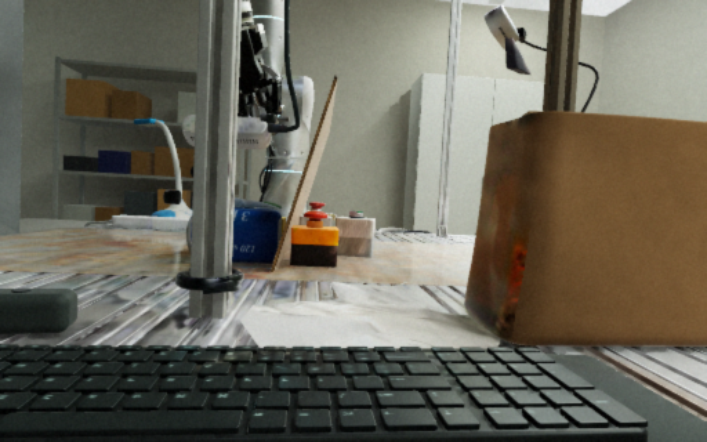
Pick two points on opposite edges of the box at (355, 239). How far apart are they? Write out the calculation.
Real size ~ 8.7 cm
Edges: (355, 211), (355, 256)
Size in pixels = 256 - 211 = 45 px
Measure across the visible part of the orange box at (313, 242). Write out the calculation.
Real size ~ 9.1 cm
Edges: (313, 266), (315, 210)
Size in pixels = sqrt((315 - 313)**2 + (266 - 210)**2) = 56 px
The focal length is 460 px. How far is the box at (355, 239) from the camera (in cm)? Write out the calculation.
Distance from the camera = focal length * real size / size in pixels = 460 * 8.7 / 45 = 88.9 cm
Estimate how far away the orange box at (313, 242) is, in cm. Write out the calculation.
Distance from the camera = focal length * real size / size in pixels = 460 * 9.1 / 56 = 74.8 cm
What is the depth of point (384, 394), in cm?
22.4
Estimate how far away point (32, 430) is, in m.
0.177
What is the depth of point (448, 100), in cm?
150.6
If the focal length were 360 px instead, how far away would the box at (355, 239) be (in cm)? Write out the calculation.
Distance from the camera = focal length * real size / size in pixels = 360 * 8.7 / 45 = 69.6 cm
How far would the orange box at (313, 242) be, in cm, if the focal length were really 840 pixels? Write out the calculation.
Distance from the camera = focal length * real size / size in pixels = 840 * 9.1 / 56 = 136.5 cm
